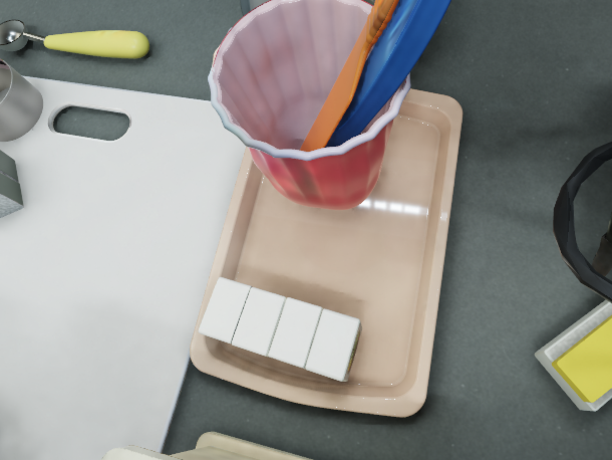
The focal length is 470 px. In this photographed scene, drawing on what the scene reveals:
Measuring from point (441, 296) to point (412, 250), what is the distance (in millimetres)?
34

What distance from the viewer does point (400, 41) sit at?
196mm

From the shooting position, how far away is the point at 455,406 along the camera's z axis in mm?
277

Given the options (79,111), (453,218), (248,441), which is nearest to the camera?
(248,441)

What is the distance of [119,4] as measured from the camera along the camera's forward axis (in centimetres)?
42.6

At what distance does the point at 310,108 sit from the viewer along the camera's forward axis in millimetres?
324

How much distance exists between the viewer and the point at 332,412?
11.28 inches

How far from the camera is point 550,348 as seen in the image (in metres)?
0.259

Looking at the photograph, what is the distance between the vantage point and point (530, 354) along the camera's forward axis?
0.279 meters

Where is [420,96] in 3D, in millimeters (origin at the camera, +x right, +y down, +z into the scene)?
(81, -94, 332)

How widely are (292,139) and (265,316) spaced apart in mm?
132

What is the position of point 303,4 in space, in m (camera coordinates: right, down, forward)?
(-0.001, -0.120, 0.250)

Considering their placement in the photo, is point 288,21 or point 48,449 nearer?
point 288,21

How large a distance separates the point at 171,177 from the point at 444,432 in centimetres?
24.9

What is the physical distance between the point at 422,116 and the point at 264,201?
128 mm

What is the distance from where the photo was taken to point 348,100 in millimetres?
226

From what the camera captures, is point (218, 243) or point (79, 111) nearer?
point (218, 243)
